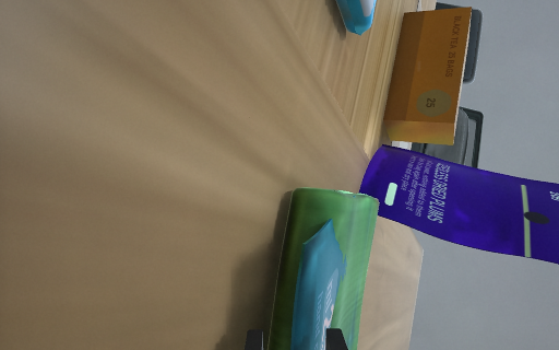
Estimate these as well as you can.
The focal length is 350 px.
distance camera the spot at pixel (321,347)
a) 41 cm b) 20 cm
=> b
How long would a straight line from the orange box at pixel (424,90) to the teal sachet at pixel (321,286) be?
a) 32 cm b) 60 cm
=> a
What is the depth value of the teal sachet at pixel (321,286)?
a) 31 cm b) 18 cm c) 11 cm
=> b
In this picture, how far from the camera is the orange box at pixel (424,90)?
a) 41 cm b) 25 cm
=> a
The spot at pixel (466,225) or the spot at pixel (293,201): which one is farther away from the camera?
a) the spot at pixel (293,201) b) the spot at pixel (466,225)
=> b
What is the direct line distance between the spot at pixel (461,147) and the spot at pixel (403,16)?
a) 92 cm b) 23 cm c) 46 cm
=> a
